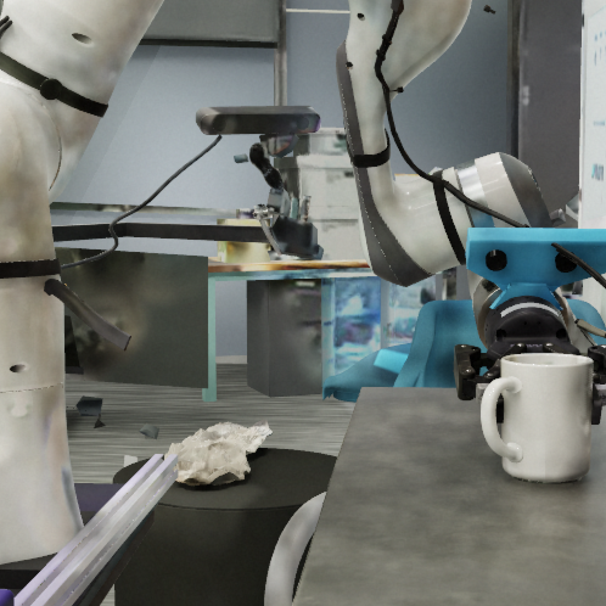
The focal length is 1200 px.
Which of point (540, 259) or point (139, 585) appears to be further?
point (139, 585)

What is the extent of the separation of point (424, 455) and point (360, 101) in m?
0.331

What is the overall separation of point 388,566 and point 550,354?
0.331 metres

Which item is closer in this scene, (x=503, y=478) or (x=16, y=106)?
(x=16, y=106)

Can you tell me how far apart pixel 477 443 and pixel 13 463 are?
0.436m

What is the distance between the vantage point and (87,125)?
1.011 m

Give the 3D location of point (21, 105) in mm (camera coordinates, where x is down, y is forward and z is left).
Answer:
(-149, 904, 213)

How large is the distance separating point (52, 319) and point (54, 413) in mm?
78

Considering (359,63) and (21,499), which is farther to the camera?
(359,63)

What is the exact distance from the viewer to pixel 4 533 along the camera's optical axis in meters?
0.949

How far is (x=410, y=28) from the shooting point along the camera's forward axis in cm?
105.7

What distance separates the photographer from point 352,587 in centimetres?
73.2

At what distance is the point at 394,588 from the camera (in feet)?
2.392

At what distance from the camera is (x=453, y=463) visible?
1.059 m

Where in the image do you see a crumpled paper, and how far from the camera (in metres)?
(203,461), 2.873 metres

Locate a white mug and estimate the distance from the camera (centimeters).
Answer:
(556,454), 97.2 centimeters

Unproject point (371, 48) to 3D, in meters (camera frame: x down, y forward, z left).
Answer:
(-0.229, 1.079, -0.062)

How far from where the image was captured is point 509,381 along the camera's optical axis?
0.973 metres

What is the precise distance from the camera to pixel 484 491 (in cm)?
96.2
